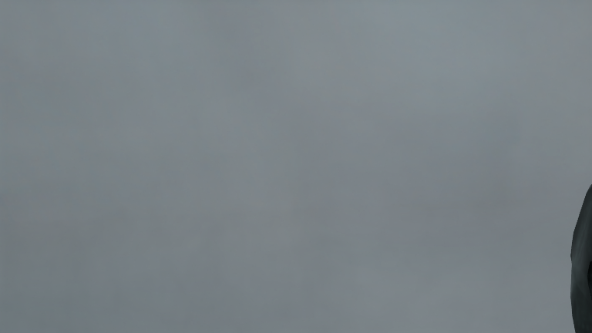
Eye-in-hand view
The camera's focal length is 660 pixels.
Less than 4.1 cm between the lens and point 584,252?
Options: No | Yes
=> No
Please report the distance between the lens and point 578,331.
Options: 19.1 cm | 10.0 cm
=> 10.0 cm
distance point 586,287 and point 578,238
=> 1.0 cm.
Find the distance between point 577,223 and point 584,252.
=> 0.8 cm.
Work out how far point 573,311 is from the camera's viewpoint.
Options: 10.2 cm | 36.1 cm | 15.6 cm | 23.7 cm
=> 10.2 cm
Give the depth of point 577,223 relative to the camera.
Options: 6.0 cm | 10.6 cm | 18.7 cm
=> 10.6 cm
Quick one: depth of point 578,238?
Options: 10.5 cm | 5.4 cm
=> 10.5 cm
